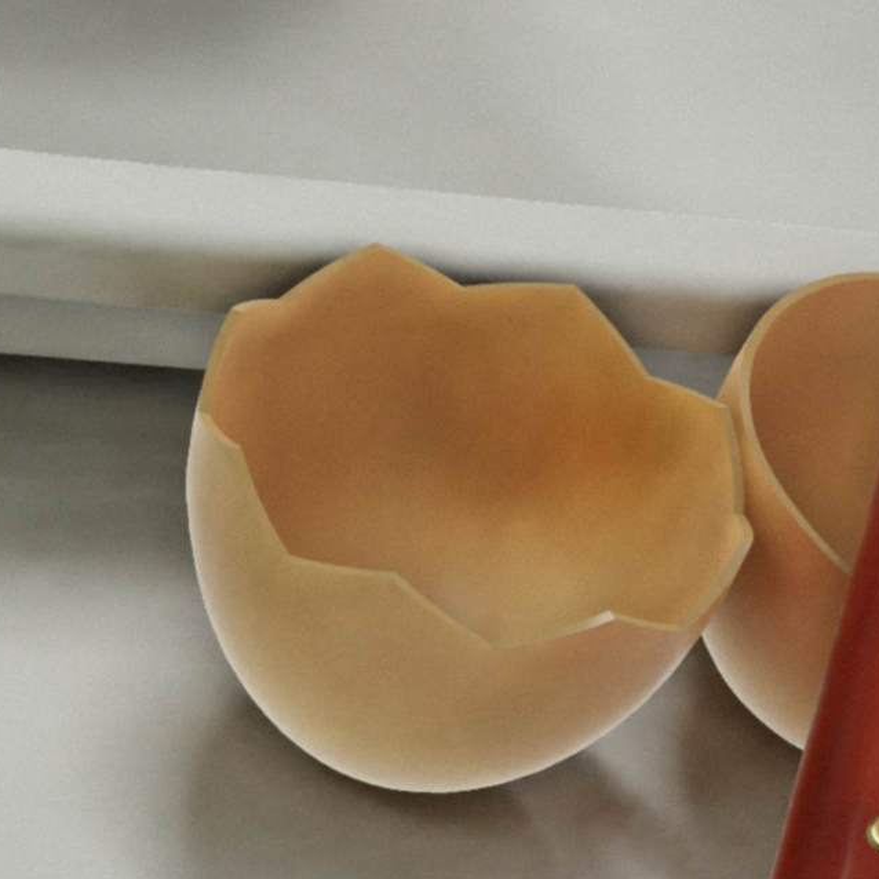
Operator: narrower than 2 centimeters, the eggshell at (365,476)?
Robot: No.
